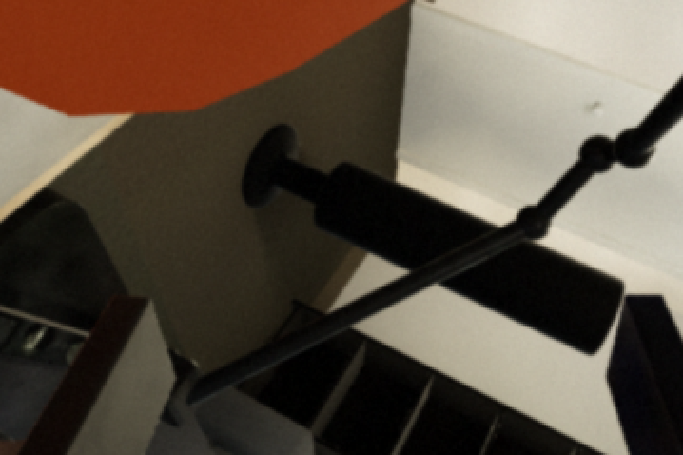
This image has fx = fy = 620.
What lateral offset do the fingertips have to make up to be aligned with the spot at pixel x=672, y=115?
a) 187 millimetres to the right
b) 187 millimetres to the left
a) 187 millimetres to the right
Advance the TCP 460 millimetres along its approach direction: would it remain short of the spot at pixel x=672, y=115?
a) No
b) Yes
a) No
